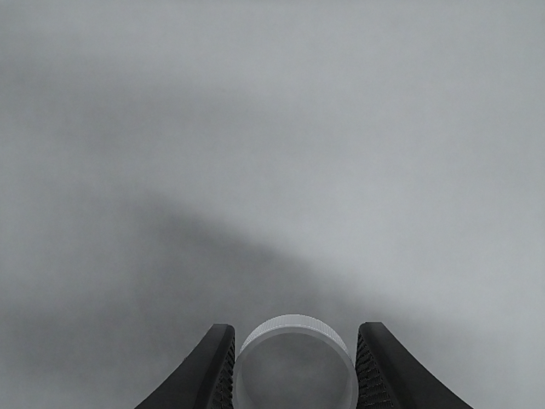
Using depth, how far is the point at (x=230, y=354) from the point at (x=480, y=330) in cm? Round it.
10 centimeters
Estimate depth: the point at (x=471, y=373). Use cm. Round it.
16 centimeters
At what distance from the camera does the point at (x=32, y=213) appear in cm? Round it.
17 centimeters
